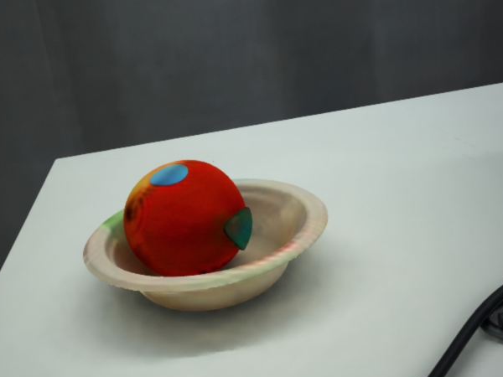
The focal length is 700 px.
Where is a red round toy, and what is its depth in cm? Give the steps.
Location: (173, 236)
Opposite edges: (132, 251), (237, 189)
Span in pixels = sqrt((237 - 132)^2 + (251 - 189)^2) = 122 px
True span ≈ 7.9 cm
Distance = focal length * true span / span in pixels = 700 * 7.9 / 122 = 45.3 cm
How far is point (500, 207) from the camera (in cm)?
50.6
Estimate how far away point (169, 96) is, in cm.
103.6
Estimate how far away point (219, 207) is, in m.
0.436
